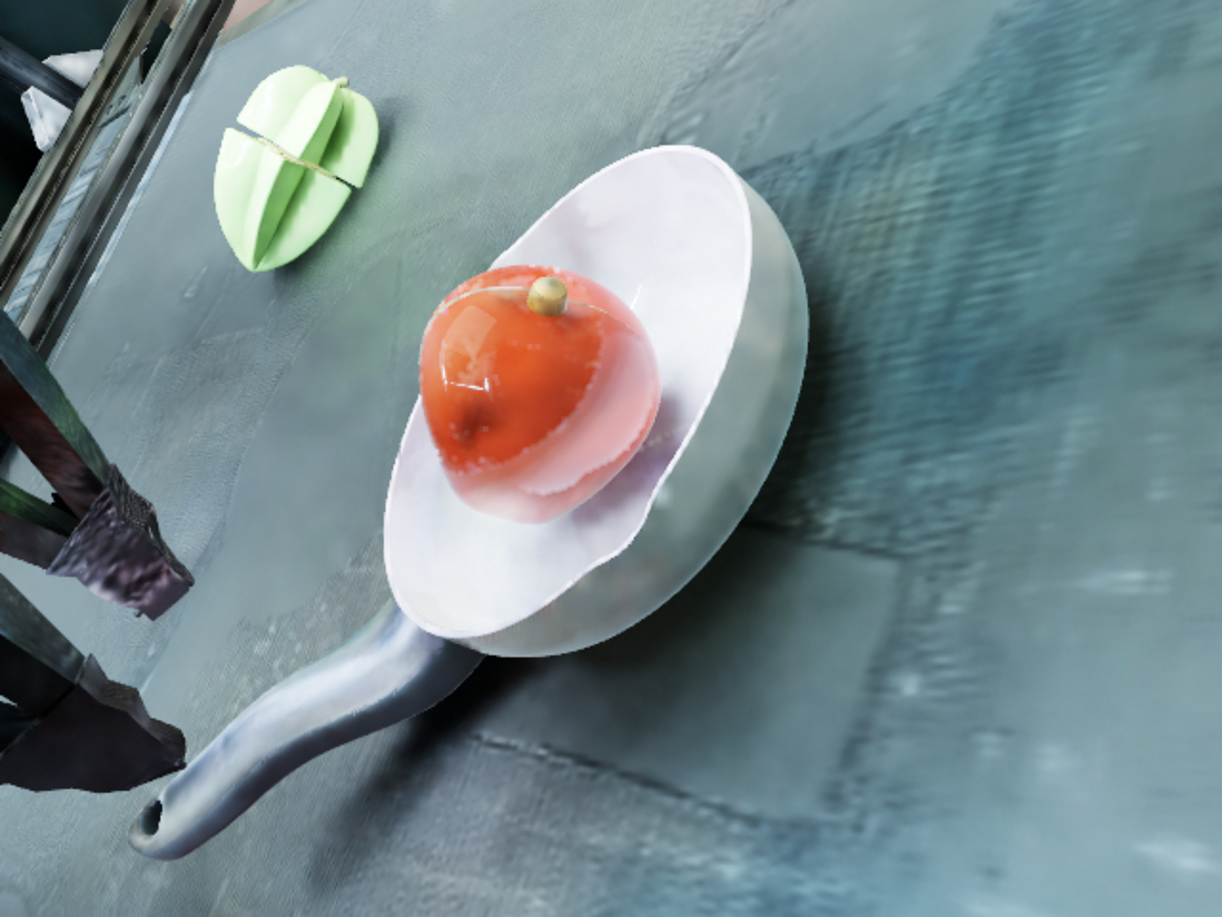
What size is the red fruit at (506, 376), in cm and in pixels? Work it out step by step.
Real size ~ 5.0 cm
Edges: (442, 311), (610, 480)
Size in the image = sqrt((610 - 442)**2 + (480 - 311)**2) = 238 px
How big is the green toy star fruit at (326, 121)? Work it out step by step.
Real size ~ 4.6 cm
Edges: (257, 87), (376, 145)
Size in the image = sqrt((376 - 257)**2 + (145 - 87)**2) = 132 px
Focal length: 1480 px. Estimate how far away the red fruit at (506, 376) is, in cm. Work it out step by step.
Distance = focal length * real size / size in the image = 1480 * 5.0 / 238 = 31.1 cm
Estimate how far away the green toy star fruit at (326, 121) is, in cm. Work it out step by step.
Distance = focal length * real size / size in the image = 1480 * 4.6 / 132 = 51.6 cm
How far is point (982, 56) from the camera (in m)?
0.31
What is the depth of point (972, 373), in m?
0.27
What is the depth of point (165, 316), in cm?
66.0
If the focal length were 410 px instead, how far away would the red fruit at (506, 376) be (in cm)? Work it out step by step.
Distance = focal length * real size / size in the image = 410 * 5.0 / 238 = 8.6 cm
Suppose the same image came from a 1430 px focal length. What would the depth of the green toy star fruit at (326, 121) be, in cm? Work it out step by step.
Distance = focal length * real size / size in the image = 1430 * 4.6 / 132 = 49.8 cm
